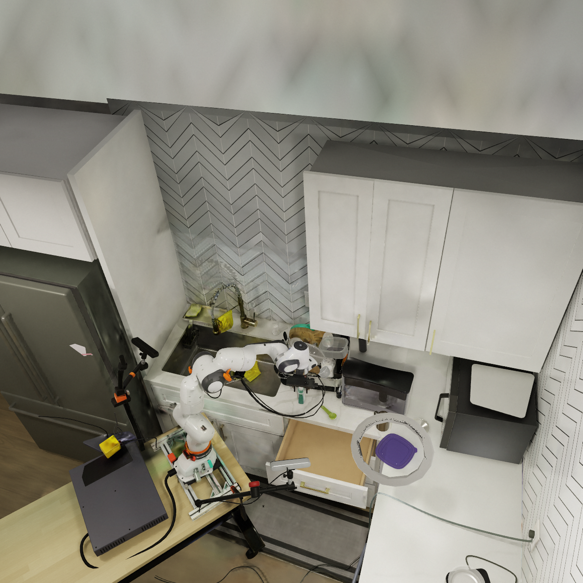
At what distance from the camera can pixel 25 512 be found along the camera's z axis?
8.848 ft

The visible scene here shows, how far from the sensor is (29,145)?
2478mm

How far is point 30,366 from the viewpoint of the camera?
9.335 feet

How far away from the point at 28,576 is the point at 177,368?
4.266 ft

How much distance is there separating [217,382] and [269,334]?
0.94 meters

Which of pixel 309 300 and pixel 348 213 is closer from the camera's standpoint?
pixel 348 213

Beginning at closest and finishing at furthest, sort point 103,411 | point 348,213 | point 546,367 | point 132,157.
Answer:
point 348,213
point 546,367
point 132,157
point 103,411

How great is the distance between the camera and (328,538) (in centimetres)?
328.6

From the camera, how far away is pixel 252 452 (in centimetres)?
329.5

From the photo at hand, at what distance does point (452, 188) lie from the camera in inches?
79.82

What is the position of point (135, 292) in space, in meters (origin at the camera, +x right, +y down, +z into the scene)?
(-0.819, 0.004, 2.809)

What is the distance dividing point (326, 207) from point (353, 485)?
53.20 inches

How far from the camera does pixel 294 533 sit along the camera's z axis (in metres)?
3.32

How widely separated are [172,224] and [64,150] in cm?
78.0

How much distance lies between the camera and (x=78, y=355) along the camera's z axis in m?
2.72

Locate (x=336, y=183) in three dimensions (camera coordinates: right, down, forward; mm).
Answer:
(180, -434, 2154)

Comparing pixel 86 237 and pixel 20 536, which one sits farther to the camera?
pixel 20 536

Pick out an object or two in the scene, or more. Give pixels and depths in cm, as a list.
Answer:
- purple lid (392,453): 265.0 cm
- cabinet door (345,241): 234.4 cm
- dispenser (354,370): 272.1 cm
- light grey tray (483,392): 246.4 cm
